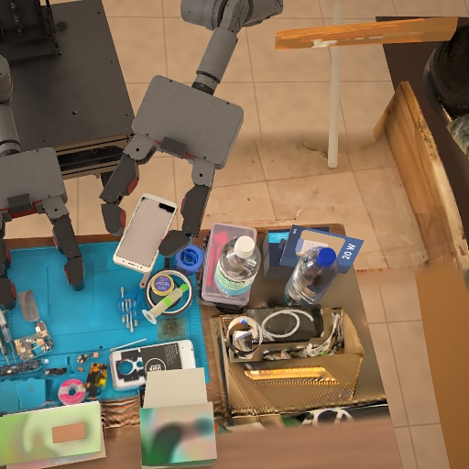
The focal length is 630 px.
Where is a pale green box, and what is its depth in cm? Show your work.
Position in the image: (53, 437)
Edge pixels: (47, 411), (53, 458)
Apparent size = sqrt((53 - 47)**2 + (458 - 411)**2) = 47 px
Physical size ~ 7.8 cm
Distance = focal length * physical size / apparent size = 630 * 7.8 / 47 = 104.6 cm
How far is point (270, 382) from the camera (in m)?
1.12
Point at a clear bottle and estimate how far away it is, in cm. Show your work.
Position in the image: (242, 271)
Edge pixels: (218, 262), (256, 274)
Apparent size = sqrt((256 - 218)**2 + (274 - 262)**2) = 40 px
Physical size ~ 7.0 cm
Distance = focal length * physical size / apparent size = 630 * 7.0 / 40 = 110.2 cm
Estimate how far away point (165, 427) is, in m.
1.00
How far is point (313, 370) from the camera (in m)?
1.12
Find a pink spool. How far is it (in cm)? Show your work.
Position in the image: (67, 384)
Edge pixels: (58, 392), (85, 392)
Apparent size = 85 - 58 = 27 px
Physical size ~ 4.7 cm
Distance = focal length * physical size / apparent size = 630 * 4.7 / 27 = 109.7 cm
